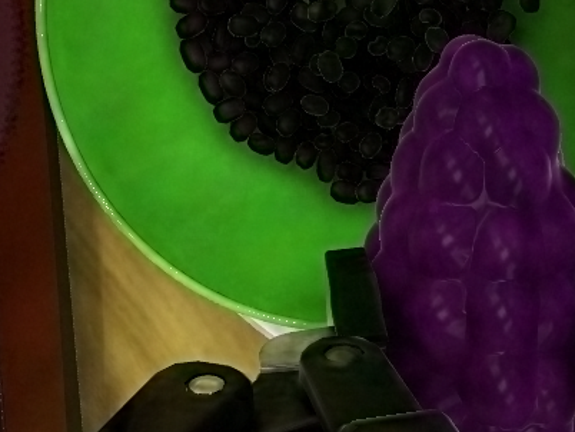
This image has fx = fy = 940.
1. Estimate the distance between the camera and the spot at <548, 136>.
6 in.
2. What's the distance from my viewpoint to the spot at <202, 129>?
12 in.
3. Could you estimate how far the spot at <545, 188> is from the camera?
6 in.
